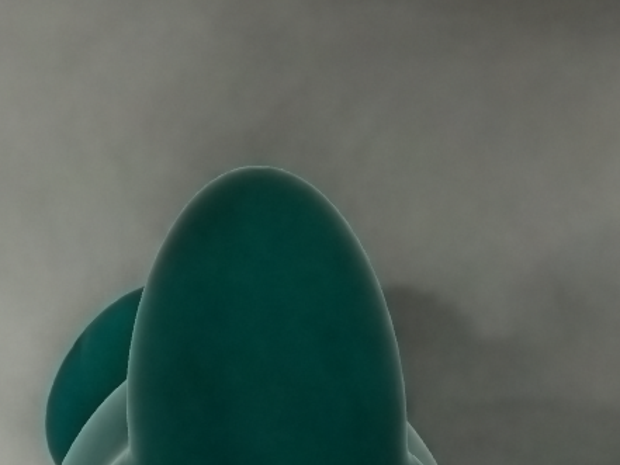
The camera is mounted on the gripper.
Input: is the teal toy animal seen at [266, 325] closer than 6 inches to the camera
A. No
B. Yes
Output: B
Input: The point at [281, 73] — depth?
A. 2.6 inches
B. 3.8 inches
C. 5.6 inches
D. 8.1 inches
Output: D
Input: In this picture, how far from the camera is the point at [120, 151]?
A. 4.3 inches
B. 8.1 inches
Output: B
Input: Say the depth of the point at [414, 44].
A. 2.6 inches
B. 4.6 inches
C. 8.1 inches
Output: C
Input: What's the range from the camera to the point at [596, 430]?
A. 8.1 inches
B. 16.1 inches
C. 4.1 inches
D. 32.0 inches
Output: A
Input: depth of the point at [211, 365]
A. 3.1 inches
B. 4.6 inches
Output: B
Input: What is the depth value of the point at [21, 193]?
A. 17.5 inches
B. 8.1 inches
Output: B
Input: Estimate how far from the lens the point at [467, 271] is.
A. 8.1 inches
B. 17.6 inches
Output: A
